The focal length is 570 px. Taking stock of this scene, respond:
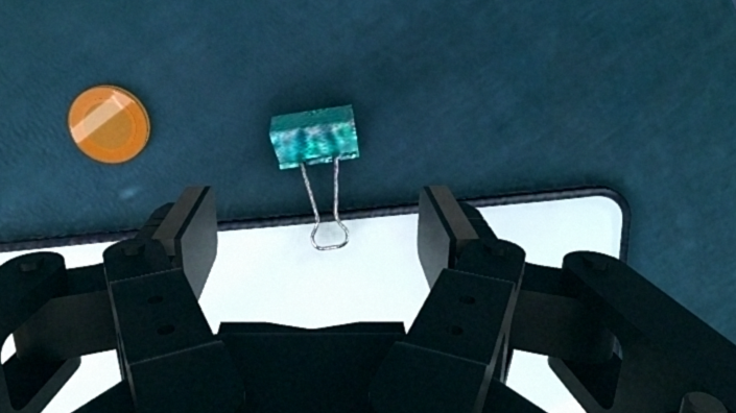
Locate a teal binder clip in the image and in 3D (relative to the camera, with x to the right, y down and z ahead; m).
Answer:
(295, 144), at (-0.028, -0.024, 0.217)

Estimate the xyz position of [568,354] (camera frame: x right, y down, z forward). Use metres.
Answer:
(0.039, 0.029, 0.119)

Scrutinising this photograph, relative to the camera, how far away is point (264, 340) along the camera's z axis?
0.091 m

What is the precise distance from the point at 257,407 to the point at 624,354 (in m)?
0.062

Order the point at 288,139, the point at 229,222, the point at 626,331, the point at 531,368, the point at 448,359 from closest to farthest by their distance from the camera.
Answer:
the point at 448,359, the point at 626,331, the point at 288,139, the point at 229,222, the point at 531,368

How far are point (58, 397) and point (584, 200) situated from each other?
0.819 ft

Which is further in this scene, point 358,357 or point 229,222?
point 229,222

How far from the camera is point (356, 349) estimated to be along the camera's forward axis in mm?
90

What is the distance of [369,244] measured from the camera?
242mm

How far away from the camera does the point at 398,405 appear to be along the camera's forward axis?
67mm

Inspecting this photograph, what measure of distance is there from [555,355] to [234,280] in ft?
0.513

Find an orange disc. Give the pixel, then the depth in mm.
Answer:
(98, 125), 212 mm

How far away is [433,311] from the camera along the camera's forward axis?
89 millimetres

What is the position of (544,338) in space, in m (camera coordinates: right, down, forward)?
(0.035, 0.026, 0.119)

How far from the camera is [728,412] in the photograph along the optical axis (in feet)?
0.263

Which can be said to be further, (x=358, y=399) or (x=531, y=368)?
(x=531, y=368)

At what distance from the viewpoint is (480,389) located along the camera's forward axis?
0.232ft

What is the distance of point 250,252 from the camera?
0.240 meters
